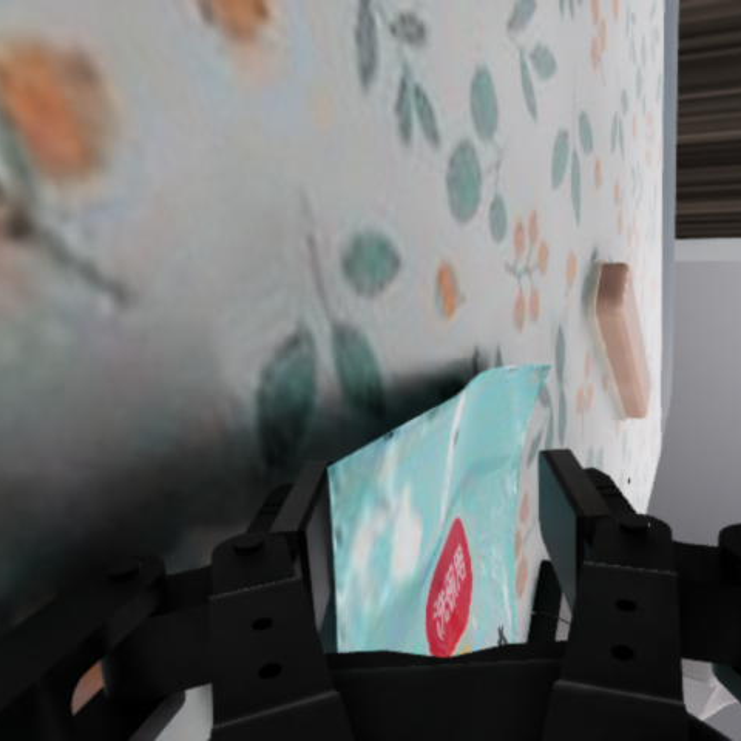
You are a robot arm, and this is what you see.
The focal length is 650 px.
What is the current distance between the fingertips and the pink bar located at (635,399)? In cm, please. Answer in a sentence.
The gap between the jaw tips and the pink bar located at (635,399) is about 42.8 cm.
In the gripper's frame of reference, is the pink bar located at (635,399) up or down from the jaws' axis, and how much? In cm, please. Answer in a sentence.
The TCP, moving up or down in the gripper frame to center on the pink bar located at (635,399), needs to go 8.6 cm down.
